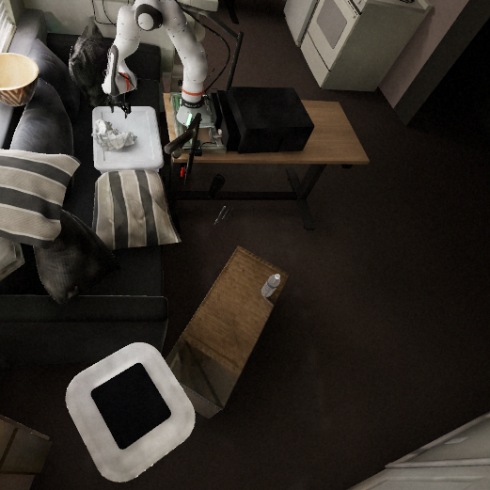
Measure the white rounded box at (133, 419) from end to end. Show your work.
Actual span ≈ 40.3 cm
Endpoints: (99, 361), (158, 460)
Span in pixels = sqrt((158 - 99)^2 + (460 - 361)^2) = 115 px
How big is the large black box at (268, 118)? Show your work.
Actual span ≈ 56.0 cm
Endpoints: (214, 121), (310, 116)
Span in pixels = sqrt((310 - 214)^2 + (121 - 116)^2) = 96 px
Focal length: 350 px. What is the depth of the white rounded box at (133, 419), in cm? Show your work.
Distance from the camera = focal length * actual span / span in pixels = 350 * 40.3 / 115 = 122.7 cm
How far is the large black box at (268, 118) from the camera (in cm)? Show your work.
Distance from the camera = focal length * actual span / span in pixels = 350 * 56.0 / 96 = 204.2 cm
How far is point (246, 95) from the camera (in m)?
2.070
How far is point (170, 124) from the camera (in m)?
2.122
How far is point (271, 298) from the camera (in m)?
2.036
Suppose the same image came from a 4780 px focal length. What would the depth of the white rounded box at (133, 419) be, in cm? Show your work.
Distance from the camera = focal length * actual span / span in pixels = 4780 * 40.3 / 115 = 1675.1 cm
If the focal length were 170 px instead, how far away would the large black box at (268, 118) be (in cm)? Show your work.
Distance from the camera = focal length * actual span / span in pixels = 170 * 56.0 / 96 = 99.2 cm
